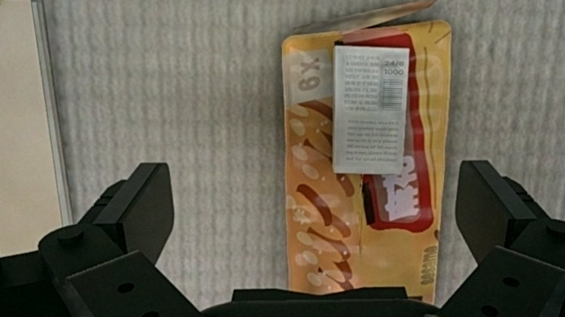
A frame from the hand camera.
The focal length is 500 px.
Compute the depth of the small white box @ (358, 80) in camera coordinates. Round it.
about 8 inches
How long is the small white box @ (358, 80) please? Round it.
about 2 inches
